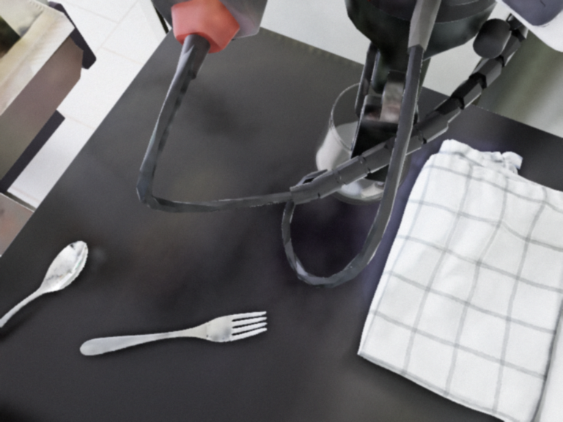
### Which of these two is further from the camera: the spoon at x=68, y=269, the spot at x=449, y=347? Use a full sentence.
As for the spoon at x=68, y=269 and the spot at x=449, y=347, the farther away is the spoon at x=68, y=269.

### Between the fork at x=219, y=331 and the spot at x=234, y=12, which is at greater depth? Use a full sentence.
Of the fork at x=219, y=331 and the spot at x=234, y=12, the camera is farther from the fork at x=219, y=331.

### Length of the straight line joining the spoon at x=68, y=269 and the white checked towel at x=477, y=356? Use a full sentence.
The distance of the spoon at x=68, y=269 from the white checked towel at x=477, y=356 is about 39.4 centimeters.

